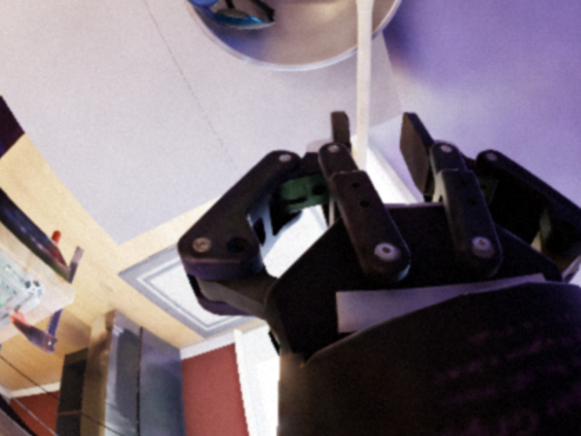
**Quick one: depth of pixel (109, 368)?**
56.3 in

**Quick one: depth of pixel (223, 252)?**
3.3 in

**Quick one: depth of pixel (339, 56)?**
10.2 in

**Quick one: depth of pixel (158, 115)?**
13.5 in

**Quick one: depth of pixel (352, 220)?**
3.3 in

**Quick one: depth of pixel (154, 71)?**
12.1 in

